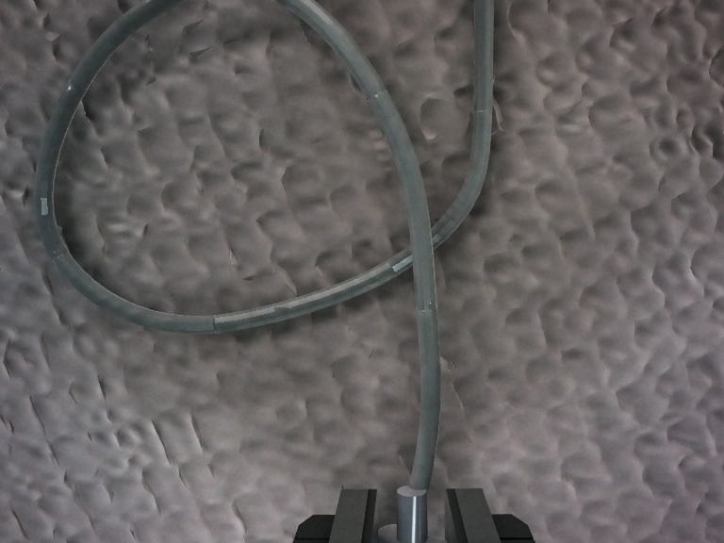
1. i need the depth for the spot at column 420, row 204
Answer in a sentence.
It's 135 mm away.
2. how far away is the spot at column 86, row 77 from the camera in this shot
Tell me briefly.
151 mm from the camera.
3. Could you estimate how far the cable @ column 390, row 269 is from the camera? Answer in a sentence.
It's about 156 mm away.
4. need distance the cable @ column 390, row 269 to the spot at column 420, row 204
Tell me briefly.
Roughly 24 mm.
